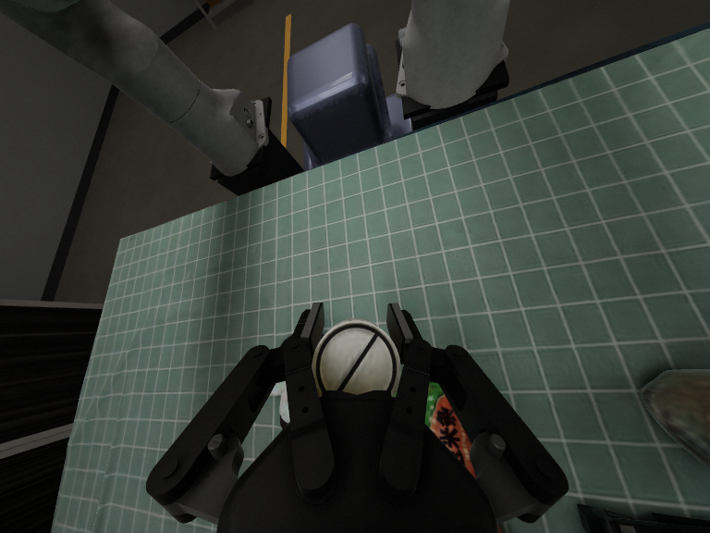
Compared with the spot at (35, 317), is the spot at (678, 140) closer to the camera? (yes/no)

Yes

What's the 3D distance the spot at (35, 317) to the spot at (114, 60)? Tell me briefly.

Straight line: 46.9 inches.

what depth is the spot at (487, 149) at
Tell me briefly.

13.1 inches or so.

Which is the more faraway one, the spot at (140, 97) or the spot at (629, 52)? Answer in a sentence.

The spot at (140, 97) is more distant.

So how far away from us is the spot at (114, 60) in this picture? Tell me briefly.

12.5 inches, roughly.

Let me check the distance from the spot at (678, 140) to the spot at (487, 149). Answer in a sentence.

I get 8.1 inches.

I need to know: is the spot at (335, 272) over 40 inches from the camera? (yes/no)

No

What's the distance between the spot at (629, 52) and the spot at (335, 272)? Answer in a sentence.

I'd say 21.2 inches.

